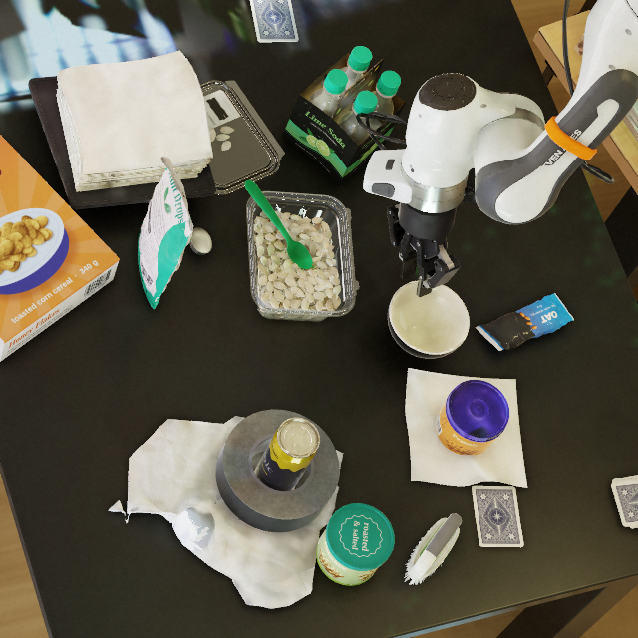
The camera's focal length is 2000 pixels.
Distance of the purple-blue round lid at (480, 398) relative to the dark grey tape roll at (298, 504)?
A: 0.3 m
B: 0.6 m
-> A: 0.3 m
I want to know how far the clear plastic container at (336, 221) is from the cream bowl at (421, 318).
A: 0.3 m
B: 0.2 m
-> B: 0.2 m
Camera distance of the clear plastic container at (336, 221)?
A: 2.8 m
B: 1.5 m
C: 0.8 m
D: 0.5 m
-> A: 2.8 m
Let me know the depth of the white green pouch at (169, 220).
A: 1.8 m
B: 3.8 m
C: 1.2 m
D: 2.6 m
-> D: 2.6 m
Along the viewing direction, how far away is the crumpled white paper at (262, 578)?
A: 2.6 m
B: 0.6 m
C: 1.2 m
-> A: 2.6 m
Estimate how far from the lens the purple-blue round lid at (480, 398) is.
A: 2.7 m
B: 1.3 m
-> A: 2.7 m
